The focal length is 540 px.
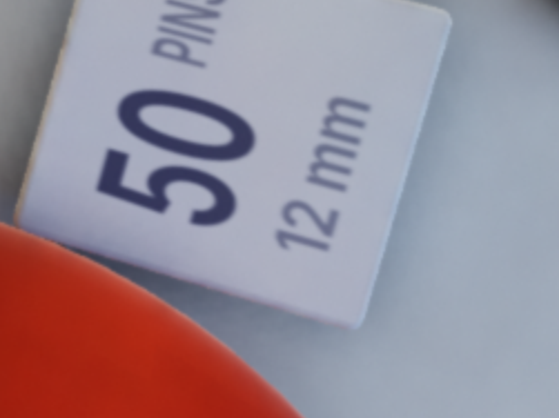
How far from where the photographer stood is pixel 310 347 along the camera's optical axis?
0.111 metres

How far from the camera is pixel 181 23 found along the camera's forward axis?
7.2 cm

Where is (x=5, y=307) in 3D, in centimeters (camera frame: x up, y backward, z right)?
(-0.8, -3.9, -2.2)

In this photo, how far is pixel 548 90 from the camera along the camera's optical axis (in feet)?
0.391

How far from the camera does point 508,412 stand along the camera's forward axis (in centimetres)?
12.3

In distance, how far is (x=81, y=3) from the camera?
68 mm

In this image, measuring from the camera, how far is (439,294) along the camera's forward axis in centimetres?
11.7

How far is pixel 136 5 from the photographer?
7.0cm

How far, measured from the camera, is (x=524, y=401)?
0.405 ft

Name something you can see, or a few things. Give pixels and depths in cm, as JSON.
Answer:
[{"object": "small white box", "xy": [279, 198], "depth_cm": 7.9}]
